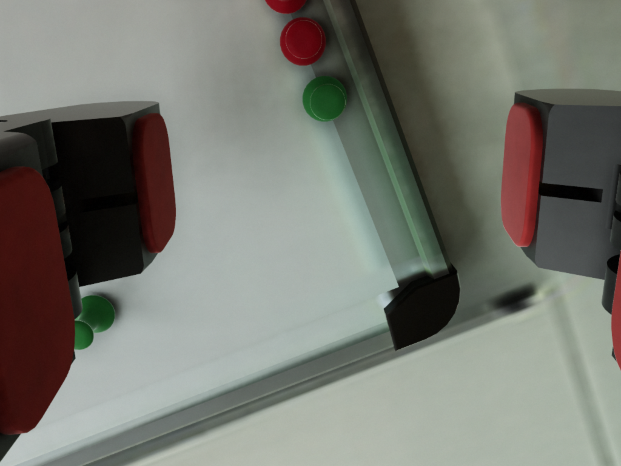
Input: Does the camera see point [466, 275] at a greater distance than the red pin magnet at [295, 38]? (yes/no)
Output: yes
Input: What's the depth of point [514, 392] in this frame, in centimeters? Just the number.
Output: 25.8
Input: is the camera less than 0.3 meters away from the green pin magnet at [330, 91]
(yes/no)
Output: yes
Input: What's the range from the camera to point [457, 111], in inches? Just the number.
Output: 8.7
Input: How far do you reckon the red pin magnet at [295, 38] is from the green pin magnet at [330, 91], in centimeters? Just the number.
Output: 1.9
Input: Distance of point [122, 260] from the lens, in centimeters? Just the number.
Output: 13.4
